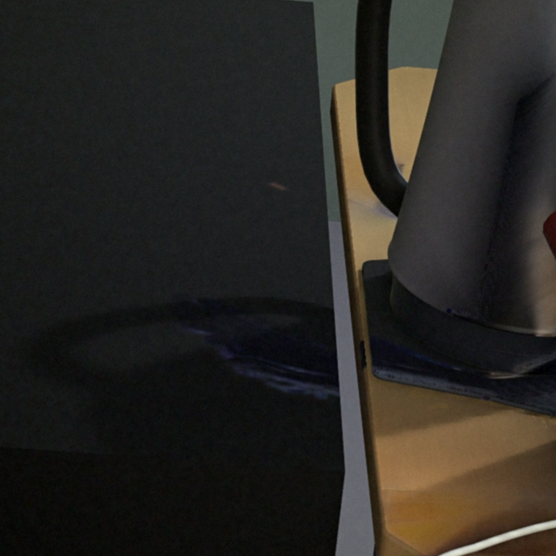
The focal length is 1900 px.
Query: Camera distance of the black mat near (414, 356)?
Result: Maybe 102.1cm.
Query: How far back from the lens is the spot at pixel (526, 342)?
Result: 100.0cm.
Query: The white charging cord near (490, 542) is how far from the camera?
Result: About 86.3cm.
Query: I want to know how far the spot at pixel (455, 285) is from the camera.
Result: The depth is 100.3cm.
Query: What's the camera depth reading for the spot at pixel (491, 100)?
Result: Maybe 97.5cm.
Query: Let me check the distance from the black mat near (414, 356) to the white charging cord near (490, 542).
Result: About 17.7cm apart.
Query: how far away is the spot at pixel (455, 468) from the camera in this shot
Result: Looks like 92.7cm.
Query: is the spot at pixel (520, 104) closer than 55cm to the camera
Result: No.
